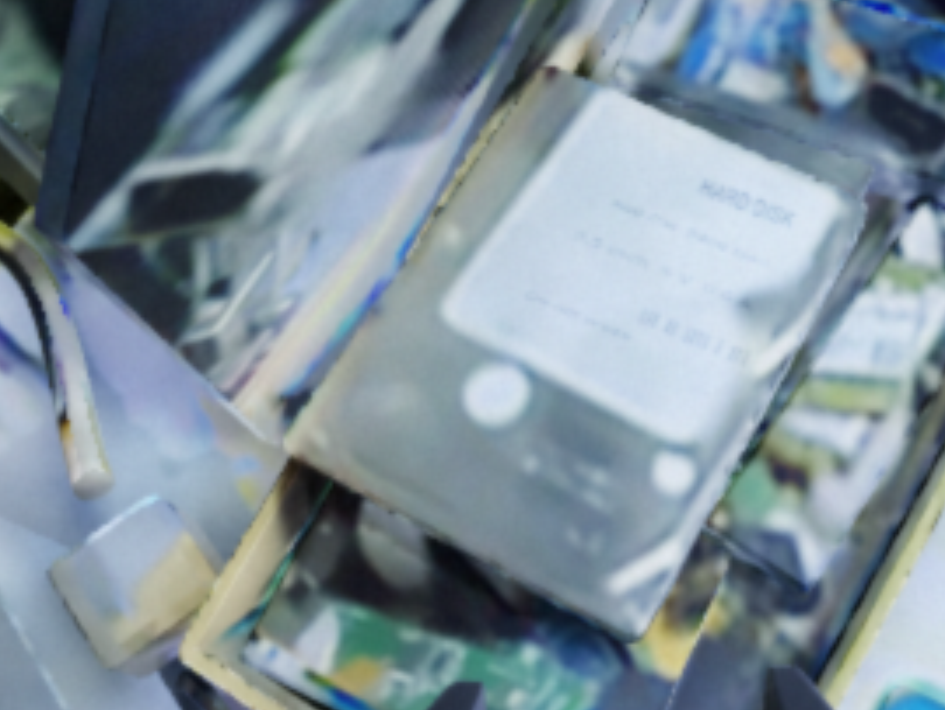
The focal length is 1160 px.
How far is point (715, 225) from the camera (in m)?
0.207
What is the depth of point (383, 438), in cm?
19.3
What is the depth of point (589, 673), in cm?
19.4
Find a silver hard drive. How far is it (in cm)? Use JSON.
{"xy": [582, 473], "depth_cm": 18.9}
